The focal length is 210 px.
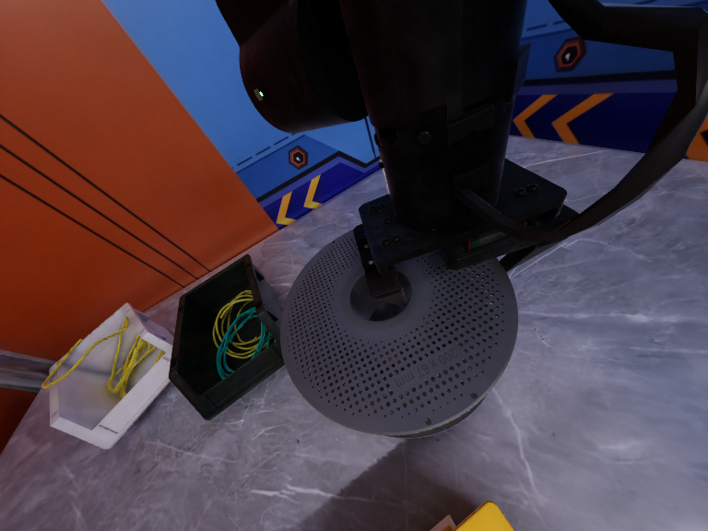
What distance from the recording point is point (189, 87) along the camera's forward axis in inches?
13.52

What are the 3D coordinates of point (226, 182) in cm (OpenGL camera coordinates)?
(-27.0, 17.7, -43.9)

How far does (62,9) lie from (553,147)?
29.62 inches

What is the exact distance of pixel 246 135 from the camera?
0.41 meters

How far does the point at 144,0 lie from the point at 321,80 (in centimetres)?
43.2

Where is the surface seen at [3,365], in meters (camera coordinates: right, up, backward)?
(-0.708, -0.202, -0.418)

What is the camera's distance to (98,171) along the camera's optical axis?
349 mm

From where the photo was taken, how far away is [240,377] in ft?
0.78

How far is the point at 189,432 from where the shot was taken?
0.858 feet

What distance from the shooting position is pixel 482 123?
75 mm

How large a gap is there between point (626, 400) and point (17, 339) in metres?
0.95

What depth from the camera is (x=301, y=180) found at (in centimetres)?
50.6

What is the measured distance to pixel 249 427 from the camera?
0.24 m

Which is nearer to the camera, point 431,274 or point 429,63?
point 429,63

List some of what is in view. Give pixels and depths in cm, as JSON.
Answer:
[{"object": "yellow cables", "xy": [124, 377], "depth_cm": 30.0}, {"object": "yellow cable", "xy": [233, 300], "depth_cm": 31.1}, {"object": "teal cable", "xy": [220, 371], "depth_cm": 27.5}]

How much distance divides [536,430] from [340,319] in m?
0.18

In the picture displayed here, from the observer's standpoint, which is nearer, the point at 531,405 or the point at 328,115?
the point at 328,115

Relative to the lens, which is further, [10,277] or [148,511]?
[10,277]
